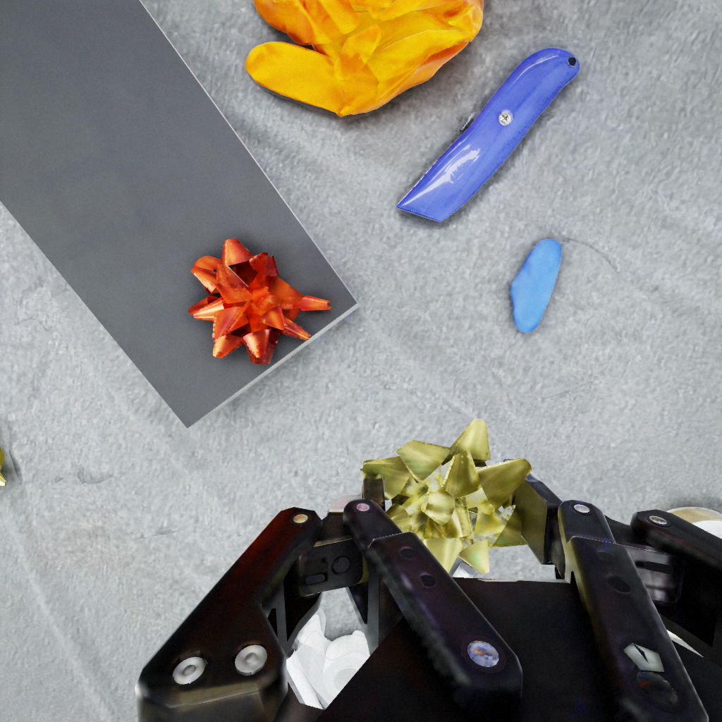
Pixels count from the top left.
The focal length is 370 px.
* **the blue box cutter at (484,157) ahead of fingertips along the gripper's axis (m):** 0.11
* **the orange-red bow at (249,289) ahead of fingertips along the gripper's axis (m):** 0.05
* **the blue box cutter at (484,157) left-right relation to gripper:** right
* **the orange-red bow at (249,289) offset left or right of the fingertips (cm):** 10 left
